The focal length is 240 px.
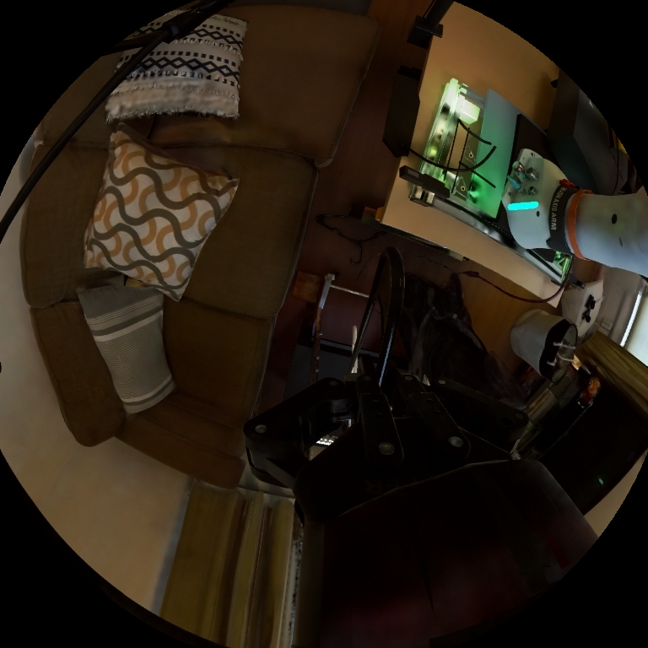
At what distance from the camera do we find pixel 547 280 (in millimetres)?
454

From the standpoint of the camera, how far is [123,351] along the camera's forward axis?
2.126ft

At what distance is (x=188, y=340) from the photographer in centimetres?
86.3

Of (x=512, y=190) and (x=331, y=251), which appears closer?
(x=512, y=190)

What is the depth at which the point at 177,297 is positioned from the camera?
72.0 cm

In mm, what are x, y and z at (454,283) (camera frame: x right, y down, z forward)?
(721, -222, 1181)

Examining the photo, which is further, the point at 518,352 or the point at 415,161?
the point at 518,352

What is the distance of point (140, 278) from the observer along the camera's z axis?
600 mm

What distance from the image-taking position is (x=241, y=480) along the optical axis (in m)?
1.130

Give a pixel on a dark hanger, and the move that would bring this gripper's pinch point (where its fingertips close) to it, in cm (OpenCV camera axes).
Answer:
(388,297), offset (-0.1, -4.5, -4.3)

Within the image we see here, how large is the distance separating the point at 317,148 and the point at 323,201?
0.461m

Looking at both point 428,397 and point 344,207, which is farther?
point 344,207

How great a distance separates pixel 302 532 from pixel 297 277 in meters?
1.069

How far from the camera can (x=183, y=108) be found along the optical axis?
0.373 m

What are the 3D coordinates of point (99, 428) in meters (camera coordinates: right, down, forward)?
(-1.007, 0.468, 0.668)

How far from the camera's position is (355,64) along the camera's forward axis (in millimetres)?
441

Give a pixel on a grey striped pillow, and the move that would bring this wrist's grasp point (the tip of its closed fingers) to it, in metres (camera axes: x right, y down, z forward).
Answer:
[116, 309], offset (-0.716, -0.079, 0.408)

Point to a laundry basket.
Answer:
(547, 331)

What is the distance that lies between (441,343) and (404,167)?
0.835 m

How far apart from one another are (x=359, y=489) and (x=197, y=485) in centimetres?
127.7

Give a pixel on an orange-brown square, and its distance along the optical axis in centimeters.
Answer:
(305, 284), 118.2 centimeters

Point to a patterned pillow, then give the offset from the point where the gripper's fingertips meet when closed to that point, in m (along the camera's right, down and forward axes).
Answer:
(159,226), offset (-0.477, -0.293, 0.334)
